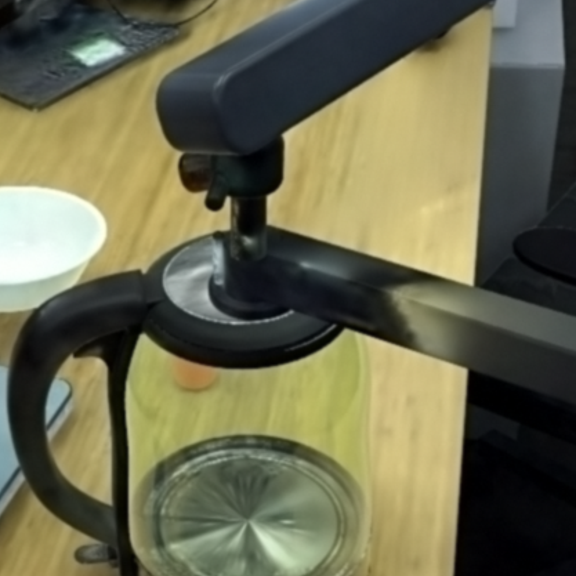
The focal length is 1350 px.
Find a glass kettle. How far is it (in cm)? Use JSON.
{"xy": [217, 526], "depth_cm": 77.8}
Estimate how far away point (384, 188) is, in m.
1.255
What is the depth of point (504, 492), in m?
1.951
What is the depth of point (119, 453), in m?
0.815
